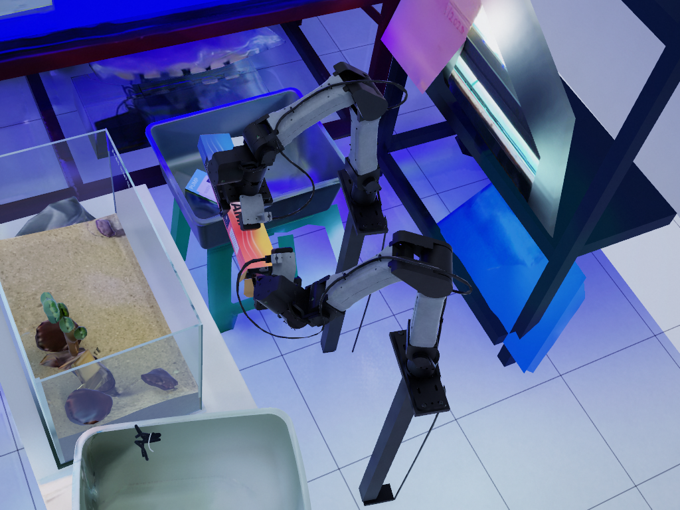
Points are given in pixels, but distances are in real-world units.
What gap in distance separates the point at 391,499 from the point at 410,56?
1287 millimetres

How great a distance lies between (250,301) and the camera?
2.79 metres

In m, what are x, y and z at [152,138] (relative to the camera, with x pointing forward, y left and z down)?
(2.404, 0.514, -0.320)

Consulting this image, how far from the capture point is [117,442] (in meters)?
1.69

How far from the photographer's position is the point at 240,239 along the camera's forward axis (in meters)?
1.98

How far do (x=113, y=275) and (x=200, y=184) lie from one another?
55.6 cm

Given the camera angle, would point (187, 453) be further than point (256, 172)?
No

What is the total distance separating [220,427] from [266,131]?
2.030ft

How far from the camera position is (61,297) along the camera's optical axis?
1872 millimetres

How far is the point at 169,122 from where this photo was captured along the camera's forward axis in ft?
8.04

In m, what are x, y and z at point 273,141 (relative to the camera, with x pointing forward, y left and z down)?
(1.839, 0.140, -0.238)

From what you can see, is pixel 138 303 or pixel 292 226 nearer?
pixel 138 303

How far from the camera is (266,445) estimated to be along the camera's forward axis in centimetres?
179.3

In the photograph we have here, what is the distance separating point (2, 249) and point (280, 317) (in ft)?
2.06

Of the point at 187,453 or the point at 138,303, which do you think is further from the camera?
the point at 138,303

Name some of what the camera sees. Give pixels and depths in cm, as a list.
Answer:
- small ornament (50, 304): 161.7 cm

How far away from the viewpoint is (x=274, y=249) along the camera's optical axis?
1.85 metres

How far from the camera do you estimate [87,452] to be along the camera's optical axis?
1.66 metres
